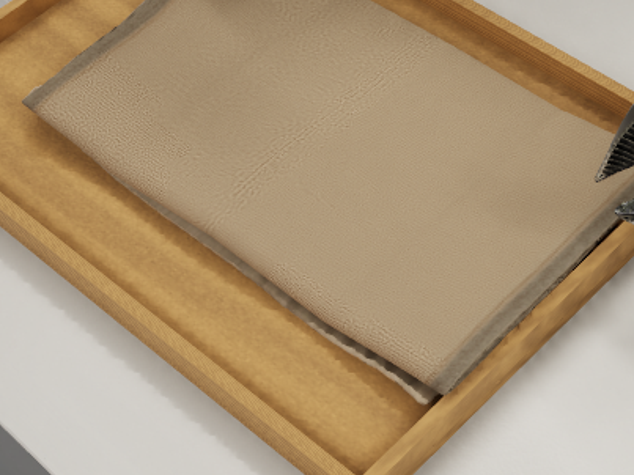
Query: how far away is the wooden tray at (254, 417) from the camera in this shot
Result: 30.5 inches.
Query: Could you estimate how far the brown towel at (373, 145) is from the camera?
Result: 34.6 inches.
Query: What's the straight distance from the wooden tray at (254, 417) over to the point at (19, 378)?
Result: 5.6 inches.
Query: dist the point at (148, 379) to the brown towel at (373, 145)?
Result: 7.4 inches.
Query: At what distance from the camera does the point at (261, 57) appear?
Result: 37.0 inches.
